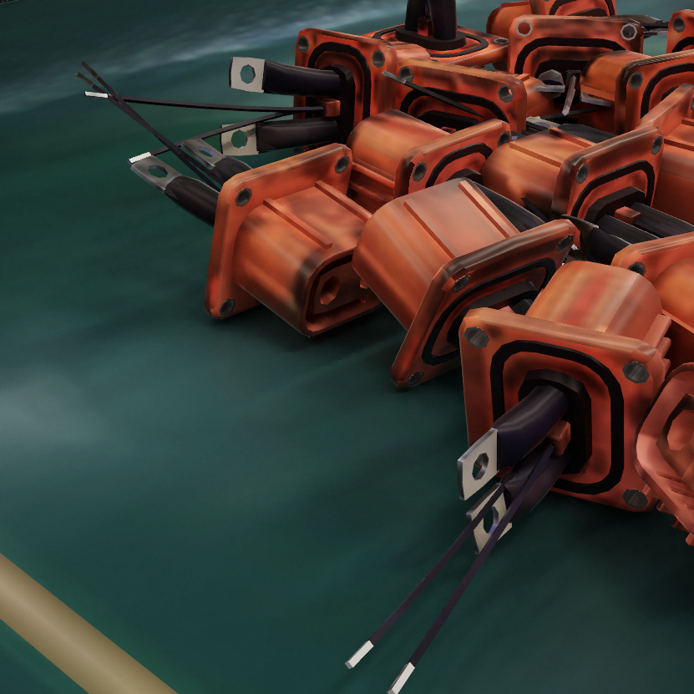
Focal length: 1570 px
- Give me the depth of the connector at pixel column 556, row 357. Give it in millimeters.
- 280 mm
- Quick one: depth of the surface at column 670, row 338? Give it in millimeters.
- 307 mm
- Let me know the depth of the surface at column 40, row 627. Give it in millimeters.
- 267 mm
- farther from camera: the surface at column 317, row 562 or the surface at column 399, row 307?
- the surface at column 399, row 307
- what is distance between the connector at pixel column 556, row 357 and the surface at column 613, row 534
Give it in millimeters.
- 36 mm
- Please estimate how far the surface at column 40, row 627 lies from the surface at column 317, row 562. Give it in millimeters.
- 50 mm
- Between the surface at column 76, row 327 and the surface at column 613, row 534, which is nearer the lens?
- the surface at column 613, row 534
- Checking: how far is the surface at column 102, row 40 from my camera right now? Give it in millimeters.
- 582 mm
